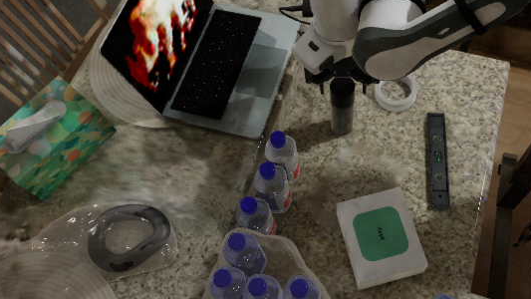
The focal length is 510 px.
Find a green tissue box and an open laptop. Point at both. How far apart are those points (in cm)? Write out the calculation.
Green tissue box: pixel (63, 144), depth ≈ 96.7 cm
Open laptop: pixel (154, 39), depth ≈ 103.1 cm
Difference across the image ≈ 25.8 cm
Depth difference = 103.1 - 96.7 = 6.4 cm
Distance = √(difference across the image² + depth difference²) = √(25.8² + 6.4²) = 26.6 cm
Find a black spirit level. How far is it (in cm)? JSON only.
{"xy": [438, 128], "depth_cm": 115.7}
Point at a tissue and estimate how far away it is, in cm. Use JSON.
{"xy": [22, 131], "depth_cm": 93.6}
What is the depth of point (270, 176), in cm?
95.3
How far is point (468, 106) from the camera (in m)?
1.197
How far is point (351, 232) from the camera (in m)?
1.004
